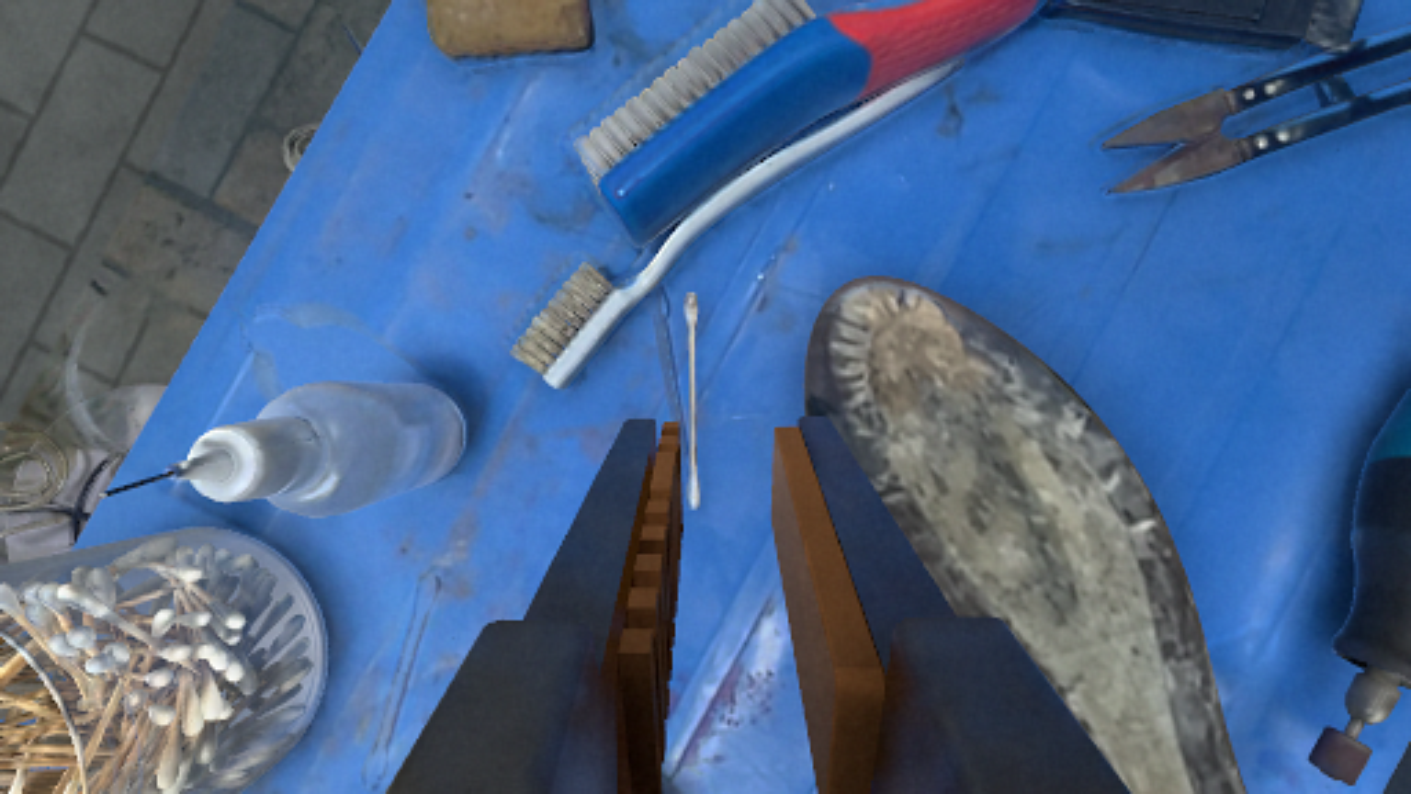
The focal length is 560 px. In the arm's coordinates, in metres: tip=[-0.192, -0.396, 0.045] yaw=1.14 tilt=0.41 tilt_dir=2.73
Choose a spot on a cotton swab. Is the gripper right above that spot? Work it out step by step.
Cotton swab: at (693, 420)
Where the gripper would land: (721, 436)
Offset right in the picture ≈ -0.009 m
Offset up in the picture ≈ 0.006 m
Picture right, in the arm's axes = (cos(yaw), sin(yaw)) = (cos(1.14), sin(1.14)) = (0.418, 0.909)
Picture up, in the arm's axes = (-sin(yaw), cos(yaw)) = (-0.909, 0.418)
Move = offset right × picture right + offset up × picture up = -0.009 × (0.418, 0.909) + 0.006 × (-0.909, 0.418) = (-0.009, -0.006) m
Target = tip + move = (-0.192, -0.396) + (-0.009, -0.006) = (-0.201, -0.402) m
Length of the move = √((-0.009)² + (-0.006)²) = 0.011 m
Lined up (within 0.02 m)? 0.011 < 0.02, so yes
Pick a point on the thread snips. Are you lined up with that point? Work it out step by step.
Thread snips: at (1197, 133)
Where the gripper would land: (721, 436)
Offset right in the picture ≈ 0.154 m
Offset up in the picture ≈ 0.097 m
Picture right, in the arm's axes = (cos(yaw), sin(yaw)) = (cos(1.14), sin(1.14)) = (0.418, 0.909)
Picture up, in the arm's axes = (-sin(yaw), cos(yaw)) = (-0.909, 0.418)
Move = offset right × picture right + offset up × picture up = 0.154 × (0.418, 0.909) + 0.097 × (-0.909, 0.418) = (-0.024, 0.181) m
Target = tip + move = (-0.192, -0.396) + (-0.024, 0.181) = (-0.216, -0.215) m
Length of the move = √((-0.024)² + 0.181²) = 0.183 m
Lined up (within 0.02 m)? 0.183 ≥ 0.02, so no
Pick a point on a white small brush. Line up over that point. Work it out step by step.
White small brush: at (596, 332)
Where the gripper would land: (721, 436)
Offset right in the picture ≈ -0.039 m
Offset up in the picture ≈ 0.035 m
Picture right, in the arm's axes = (cos(yaw), sin(yaw)) = (cos(1.14), sin(1.14)) = (0.418, 0.909)
Picture up, in the arm's axes = (-sin(yaw), cos(yaw)) = (-0.909, 0.418)
Move = offset right × picture right + offset up × picture up = -0.039 × (0.418, 0.909) + 0.035 × (-0.909, 0.418) = (-0.048, -0.021) m
Target = tip + move = (-0.192, -0.396) + (-0.048, -0.021) = (-0.240, -0.417) m
Length of the move = √((-0.048)² + (-0.021)²) = 0.052 m
Lined up to begin with (within 0.02 m)? 0.052 ≥ 0.02, so no
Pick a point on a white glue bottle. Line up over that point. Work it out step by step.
White glue bottle: at (387, 445)
Where the gripper would land: (721, 436)
Offset right in the picture ≈ -0.083 m
Offset up in the picture ≈ 0.001 m
Picture right, in the arm's axes = (cos(yaw), sin(yaw)) = (cos(1.14), sin(1.14)) = (0.418, 0.909)
Picture up, in the arm's axes = (-sin(yaw), cos(yaw)) = (-0.909, 0.418)
Move = offset right × picture right + offset up × picture up = -0.083 × (0.418, 0.909) + 0.001 × (-0.909, 0.418) = (-0.036, -0.075) m
Target = tip + move = (-0.192, -0.396) + (-0.036, -0.075) = (-0.228, -0.471) m
Length of the move = √((-0.036)² + (-0.075)²) = 0.083 m
Lined up to begin with (within 0.02 m)? 0.083 ≥ 0.02, so no
